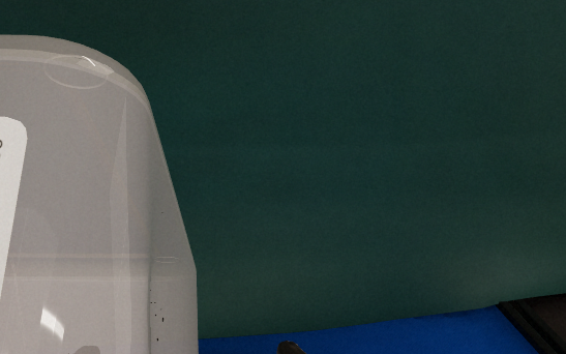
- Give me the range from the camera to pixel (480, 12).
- 15.6 inches from the camera.
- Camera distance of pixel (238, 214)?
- Roughly 16.1 inches from the viewpoint.
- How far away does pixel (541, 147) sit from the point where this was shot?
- 17.1 inches, roughly.
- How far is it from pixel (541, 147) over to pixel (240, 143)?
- 8.7 inches
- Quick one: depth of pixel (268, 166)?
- The camera is 16.0 inches from pixel (268, 166).
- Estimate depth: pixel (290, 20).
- Around 14.9 inches.
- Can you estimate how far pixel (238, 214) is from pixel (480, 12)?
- approx 8.4 inches
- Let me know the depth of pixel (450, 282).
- It's roughly 17.0 inches from the lens.
